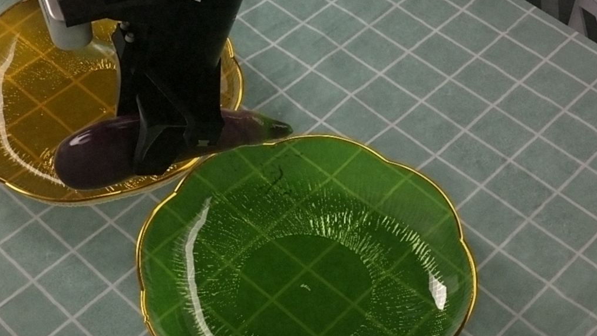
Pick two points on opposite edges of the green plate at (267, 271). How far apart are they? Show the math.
Actual size ≈ 24.7 cm
Edges: (140, 301), (471, 253)
Size in the image = √((471 − 140)² + (301 − 253)²) = 334 px
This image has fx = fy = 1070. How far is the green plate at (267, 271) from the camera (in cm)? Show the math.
Depth = focal length × actual size / size in the image = 1070 × 24.7 / 334 = 79.1 cm
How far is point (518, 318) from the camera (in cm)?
80.0
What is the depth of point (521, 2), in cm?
101.1
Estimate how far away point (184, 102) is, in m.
0.66
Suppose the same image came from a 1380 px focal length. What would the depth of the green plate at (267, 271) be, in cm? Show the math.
Depth = focal length × actual size / size in the image = 1380 × 24.7 / 334 = 102.1 cm
